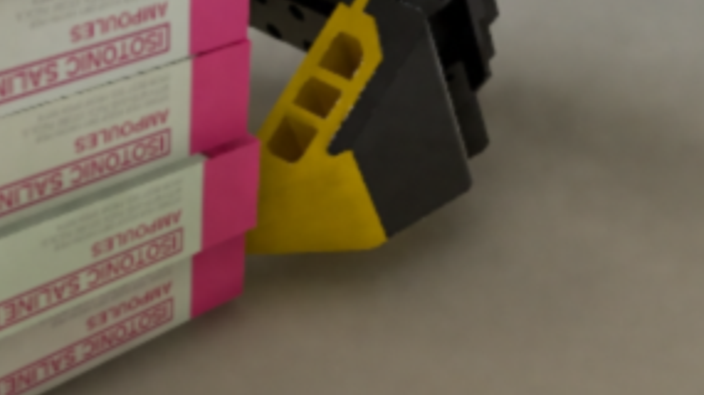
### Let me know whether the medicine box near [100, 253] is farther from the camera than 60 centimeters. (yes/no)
No.

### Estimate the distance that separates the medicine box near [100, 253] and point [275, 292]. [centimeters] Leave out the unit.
6.3

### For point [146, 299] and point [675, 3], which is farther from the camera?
point [675, 3]

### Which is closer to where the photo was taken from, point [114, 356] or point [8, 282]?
point [8, 282]

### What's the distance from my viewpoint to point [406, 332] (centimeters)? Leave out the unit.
30.4

